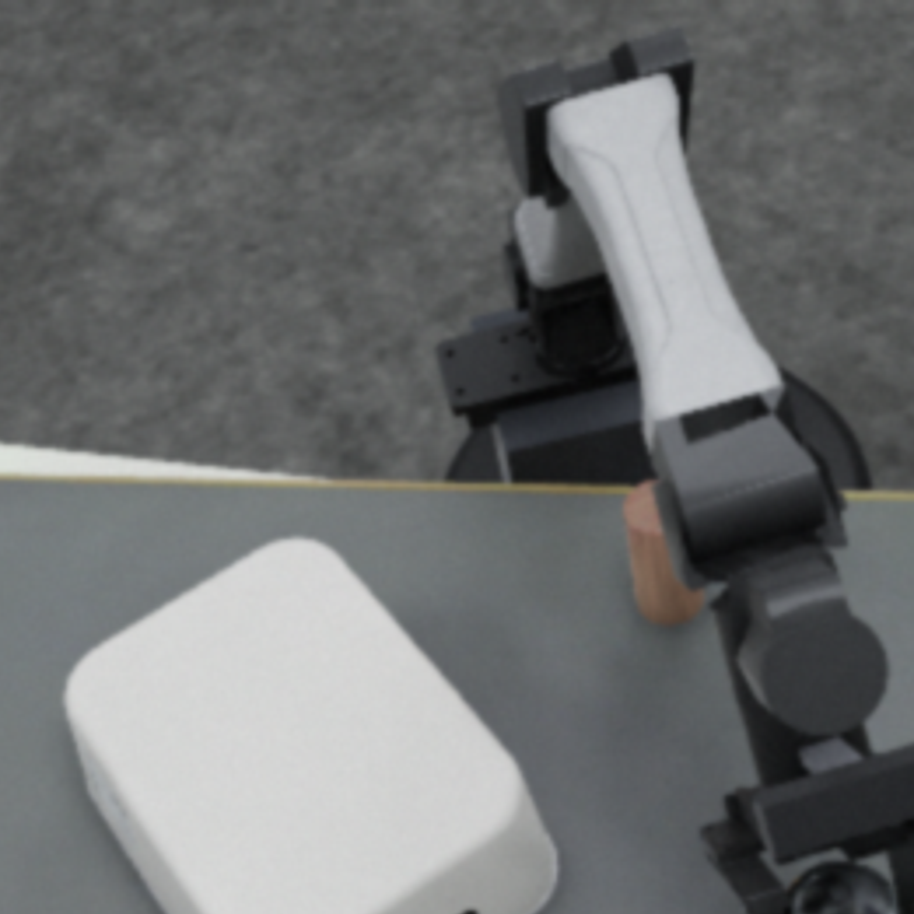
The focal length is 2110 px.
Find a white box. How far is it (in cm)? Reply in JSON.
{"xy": [295, 723], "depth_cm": 123.7}
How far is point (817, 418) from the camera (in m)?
2.179
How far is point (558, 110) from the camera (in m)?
1.061
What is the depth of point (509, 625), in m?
1.373
